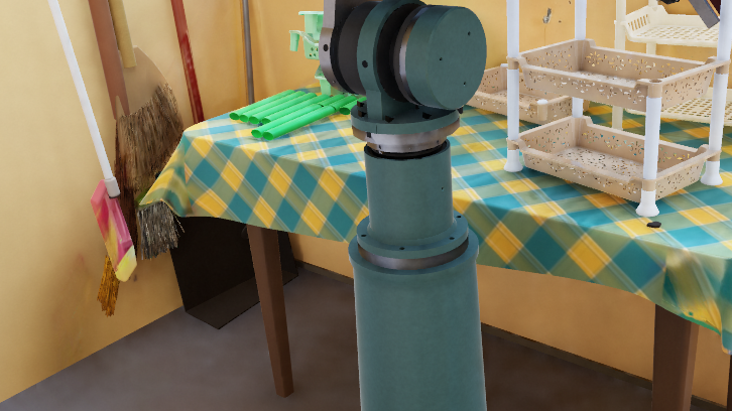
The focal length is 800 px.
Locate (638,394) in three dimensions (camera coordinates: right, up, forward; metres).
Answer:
(0.598, -0.414, 1.759)

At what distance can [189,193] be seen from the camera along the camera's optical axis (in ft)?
5.405

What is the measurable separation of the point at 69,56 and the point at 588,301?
127.8 centimetres

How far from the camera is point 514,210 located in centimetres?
114.6

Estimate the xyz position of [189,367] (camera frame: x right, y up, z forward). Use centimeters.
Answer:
(-43.7, -40.0, 200.4)

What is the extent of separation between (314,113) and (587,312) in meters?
0.770

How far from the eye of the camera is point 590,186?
1185 mm

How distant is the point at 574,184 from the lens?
1.211 meters

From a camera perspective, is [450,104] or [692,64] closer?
[450,104]

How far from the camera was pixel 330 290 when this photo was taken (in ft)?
7.560

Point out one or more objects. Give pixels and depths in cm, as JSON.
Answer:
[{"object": "red mop handle", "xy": [179, 13], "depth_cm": 204.6}, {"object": "pink brush", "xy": [103, 195], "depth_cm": 188.3}, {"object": "beige basket rack", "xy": [658, 97], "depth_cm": 102.8}, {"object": "brown broom", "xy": [153, 100], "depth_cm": 202.0}]

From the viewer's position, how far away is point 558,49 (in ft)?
4.176

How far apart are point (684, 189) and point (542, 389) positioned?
2.557 ft

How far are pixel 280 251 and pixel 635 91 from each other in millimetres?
1509

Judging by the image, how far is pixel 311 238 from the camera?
238.2 cm

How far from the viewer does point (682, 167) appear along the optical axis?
110.3cm

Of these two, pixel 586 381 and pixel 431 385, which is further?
pixel 586 381

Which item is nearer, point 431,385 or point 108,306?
point 431,385
